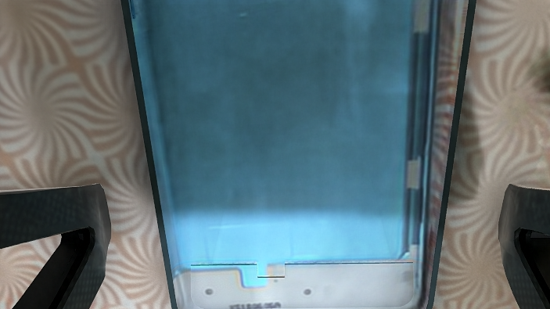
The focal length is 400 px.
how far left or right do the fingers have to go to be in line with point (236, 101)

1.6 centimetres left

Alignment to point (26, 247), two components please: lateral and vertical.

7.9 centimetres left / 1.9 centimetres down

Is the target, point (3, 151), left or right of where the fingers are?

Left

How far is it, along the gripper's heading, from the fingertips to point (3, 151)?

1.3 centimetres

Distance from the jaw tips to point (26, 247) along the approach axis?

1.4 centimetres

